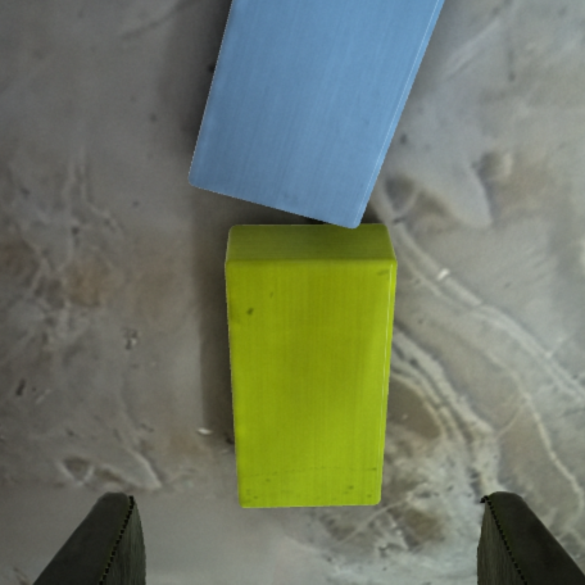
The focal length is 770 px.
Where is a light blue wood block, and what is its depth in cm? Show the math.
Location: (298, 84)
Edges: (219, 50), (406, 99)
Size in the image = √((406 - 219)² + (99 - 50)²) = 193 px
True size ≈ 2.8 cm
Distance = focal length × true size / size in the image = 770 × 2.8 / 193 = 11.2 cm
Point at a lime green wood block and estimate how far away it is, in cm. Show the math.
Location: (326, 304)
Edges: (231, 366), (389, 364)
Size in the image = √((389 - 231)² + (366 - 364)²) = 158 px
True size ≈ 2.9 cm
Distance = focal length × true size / size in the image = 770 × 2.9 / 158 = 14.1 cm
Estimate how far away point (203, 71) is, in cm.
12.8
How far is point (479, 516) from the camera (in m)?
0.183
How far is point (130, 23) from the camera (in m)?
0.123
